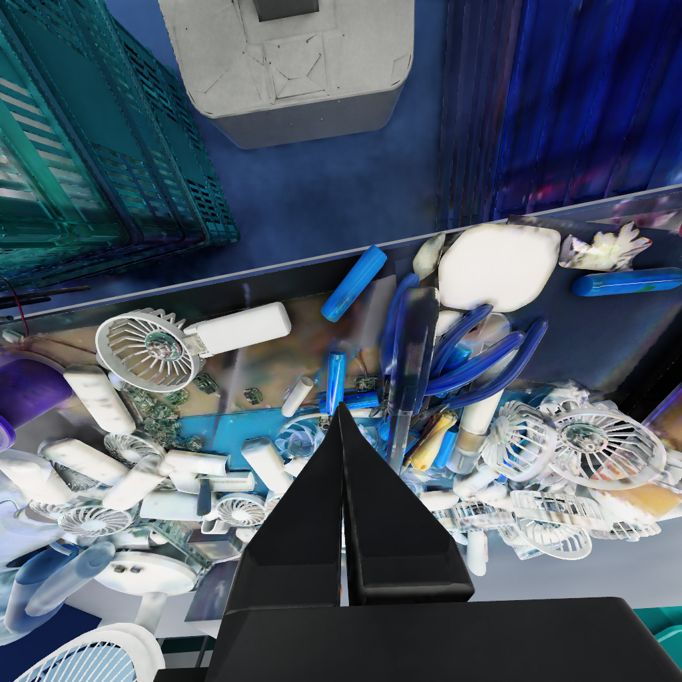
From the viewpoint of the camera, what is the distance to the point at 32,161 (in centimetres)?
27.6

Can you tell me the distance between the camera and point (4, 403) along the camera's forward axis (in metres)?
0.141

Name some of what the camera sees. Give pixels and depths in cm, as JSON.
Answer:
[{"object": "green crate", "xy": [72, 78], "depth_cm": 34.4}, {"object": "white fan component", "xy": [241, 513], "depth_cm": 24.3}, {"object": "blue battery", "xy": [338, 388], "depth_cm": 15.9}, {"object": "jagged white scrap", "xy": [603, 244], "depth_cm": 12.9}]

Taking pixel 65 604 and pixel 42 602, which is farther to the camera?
pixel 65 604

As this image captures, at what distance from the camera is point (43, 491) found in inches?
7.30

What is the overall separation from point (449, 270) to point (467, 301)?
27 mm

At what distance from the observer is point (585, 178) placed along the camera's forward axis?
0.303 meters

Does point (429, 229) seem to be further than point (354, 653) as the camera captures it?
Yes

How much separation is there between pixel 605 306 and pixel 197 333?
0.292m

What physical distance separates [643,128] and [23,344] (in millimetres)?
664

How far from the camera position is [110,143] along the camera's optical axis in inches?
15.06

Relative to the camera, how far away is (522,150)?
39.5 cm

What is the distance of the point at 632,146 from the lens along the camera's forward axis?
249mm

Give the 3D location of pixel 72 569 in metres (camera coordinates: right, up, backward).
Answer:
(-0.309, -0.263, -0.236)

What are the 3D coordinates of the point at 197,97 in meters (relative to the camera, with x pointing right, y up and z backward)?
(-0.321, 0.544, -0.457)

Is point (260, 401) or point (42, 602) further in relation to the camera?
point (42, 602)

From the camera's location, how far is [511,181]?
0.428m

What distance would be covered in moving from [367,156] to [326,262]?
80.7 centimetres
